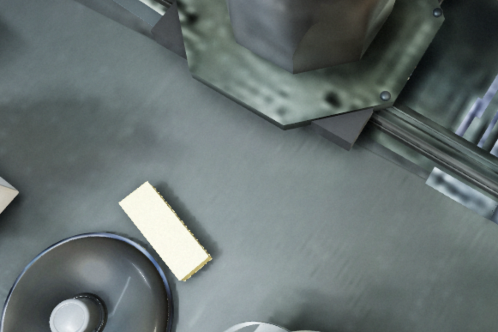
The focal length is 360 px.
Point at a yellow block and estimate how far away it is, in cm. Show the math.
Pixel: (175, 248)
Edges: (133, 191), (197, 270)
Size in pixels = √((197 - 133)² + (270 - 191)²) = 102 px
Actual size ≈ 7.8 cm
Distance = focal length · actual size / size in pixels = 360 · 7.8 / 102 = 27.5 cm
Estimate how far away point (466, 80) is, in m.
0.315
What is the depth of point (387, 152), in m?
0.299
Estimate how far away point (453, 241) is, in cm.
28.1
